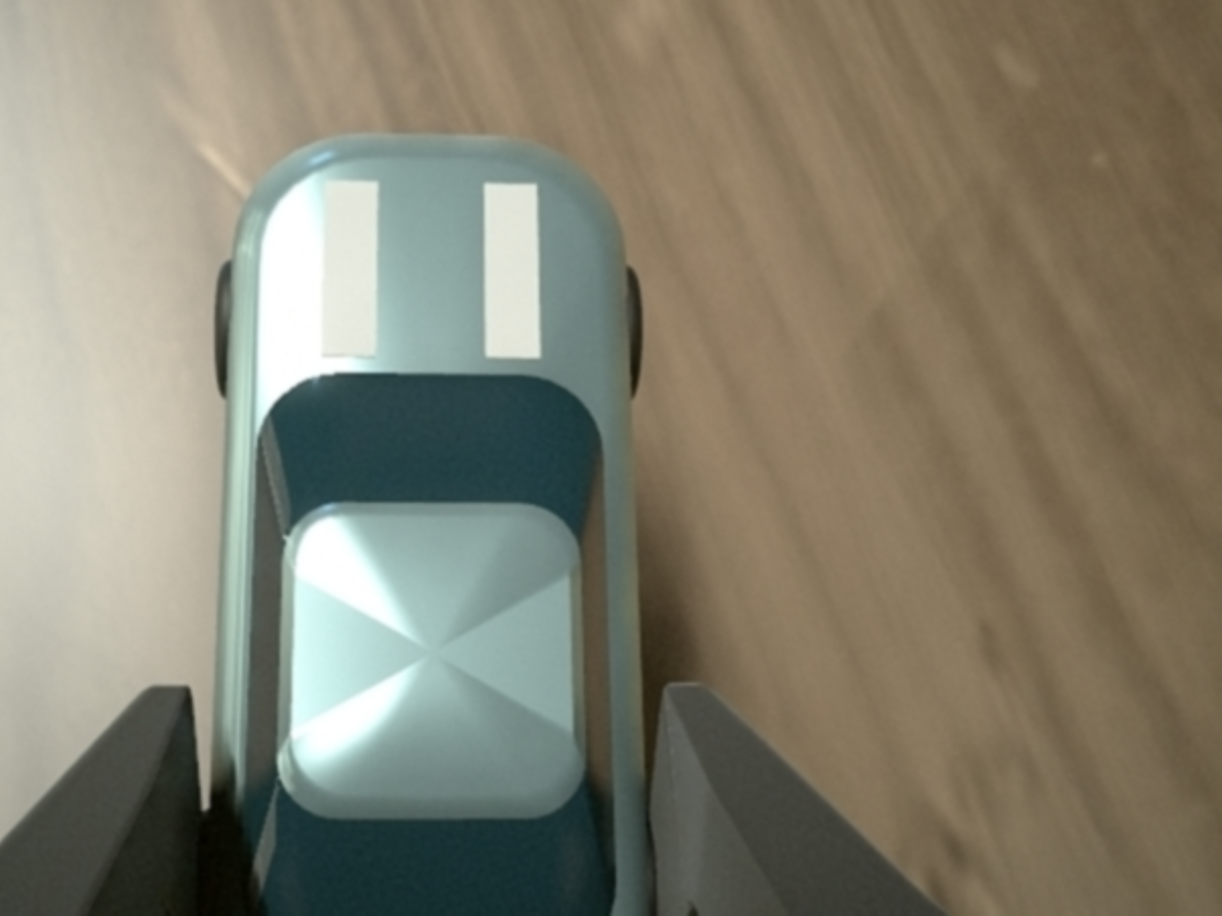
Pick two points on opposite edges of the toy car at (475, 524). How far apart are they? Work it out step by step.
Physical span: about 3.0 cm
Edges: (220, 524), (636, 524)
Span in the image = 636 - 220 = 416 px
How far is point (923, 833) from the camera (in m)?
0.16
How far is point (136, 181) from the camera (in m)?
0.18
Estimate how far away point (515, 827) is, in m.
0.11
